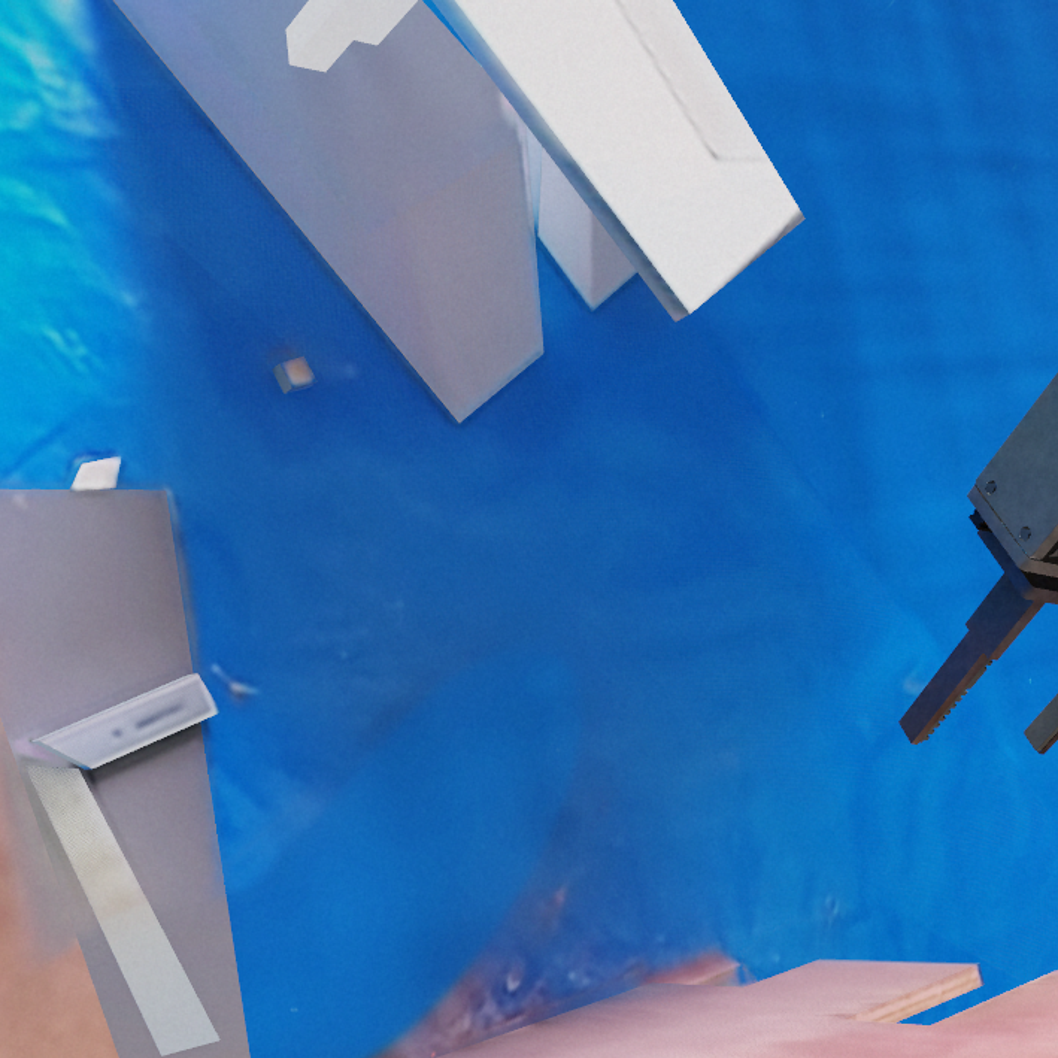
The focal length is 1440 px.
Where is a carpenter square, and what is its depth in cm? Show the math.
Location: (114, 906)
Endpoints: (50, 767), (190, 1048)
Size in pixels = √((190 - 50)² + (1048 - 767)²) = 314 px
Physical size ≈ 23.6 cm
Distance = focal length · physical size / size in pixels = 1440 · 23.6 / 314 = 108.2 cm
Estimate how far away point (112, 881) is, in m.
1.07
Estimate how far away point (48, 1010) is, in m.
1.03
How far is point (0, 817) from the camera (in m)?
1.03
